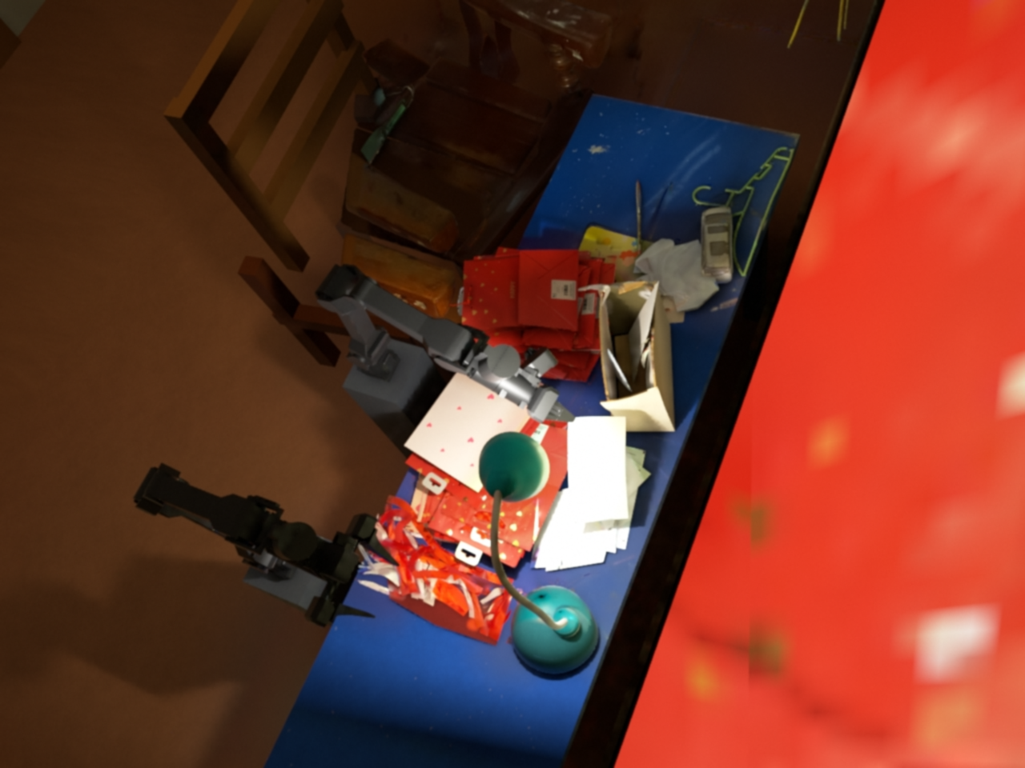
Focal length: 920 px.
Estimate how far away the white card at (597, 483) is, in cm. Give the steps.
Real size ≈ 19.3 cm
Endpoints: (596, 416), (598, 520)
Size in the image = √((598 - 596)² + (520 - 416)²) = 104 px
Distance = focal length · real size / size in the image = 920 · 19.3 / 104 = 170.7 cm
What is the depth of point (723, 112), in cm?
271.3
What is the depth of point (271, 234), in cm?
235.8
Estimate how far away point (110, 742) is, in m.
2.290
